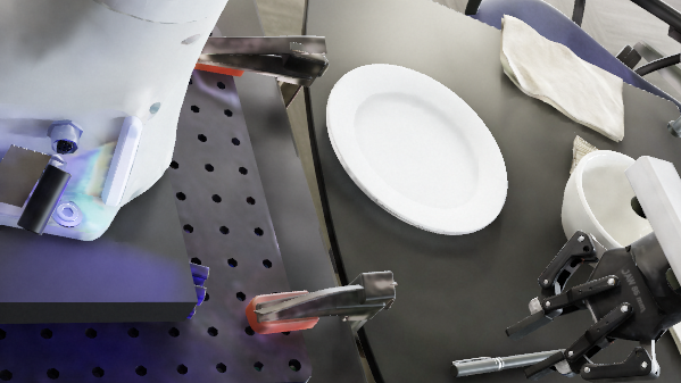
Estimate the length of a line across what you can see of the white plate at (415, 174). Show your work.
Physical span ≈ 19.2 cm
Opposite edges: (343, 76), (489, 222)
Apparent span = √((489 - 343)² + (222 - 76)²) = 206 px
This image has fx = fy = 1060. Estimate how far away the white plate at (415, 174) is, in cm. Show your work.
Depth = focal length · physical span / apparent span = 1060 · 19.2 / 206 = 98.8 cm
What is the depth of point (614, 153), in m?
1.05
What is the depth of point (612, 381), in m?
0.86
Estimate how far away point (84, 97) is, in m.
0.54
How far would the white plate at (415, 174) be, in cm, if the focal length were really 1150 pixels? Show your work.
Depth = focal length · physical span / apparent span = 1150 · 19.2 / 206 = 107.2 cm
